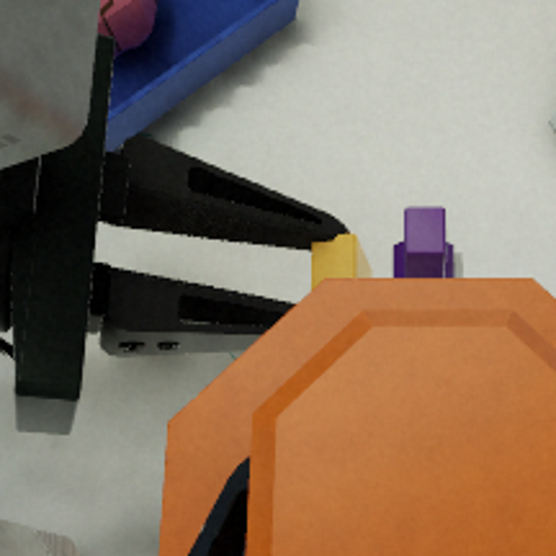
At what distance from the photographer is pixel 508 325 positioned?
4.05 inches

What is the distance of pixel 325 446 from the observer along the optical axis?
0.328ft

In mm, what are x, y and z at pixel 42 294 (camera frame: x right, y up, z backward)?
(-59, -5, -227)

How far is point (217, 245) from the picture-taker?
35.9cm

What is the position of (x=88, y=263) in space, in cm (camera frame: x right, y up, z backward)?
(-4.8, 0.3, -23.3)

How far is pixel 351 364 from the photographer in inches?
4.08

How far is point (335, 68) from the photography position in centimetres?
38.5

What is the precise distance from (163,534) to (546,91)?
11.05 inches

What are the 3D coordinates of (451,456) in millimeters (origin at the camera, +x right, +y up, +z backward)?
(21, -21, -97)

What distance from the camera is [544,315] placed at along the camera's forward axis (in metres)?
0.165

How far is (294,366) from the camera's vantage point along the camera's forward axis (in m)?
0.169

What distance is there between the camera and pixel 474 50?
0.379 metres

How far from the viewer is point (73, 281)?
230mm
